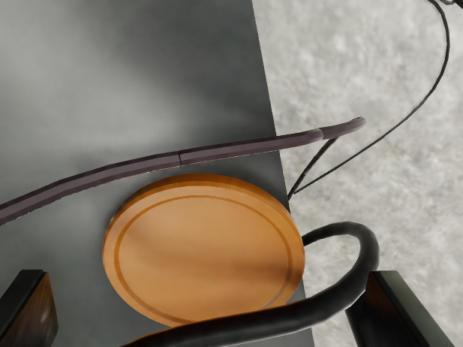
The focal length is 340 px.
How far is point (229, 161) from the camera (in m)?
0.103
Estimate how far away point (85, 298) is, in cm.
13.2
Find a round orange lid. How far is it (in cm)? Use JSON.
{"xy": [163, 231], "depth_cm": 10.9}
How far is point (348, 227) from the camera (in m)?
0.189
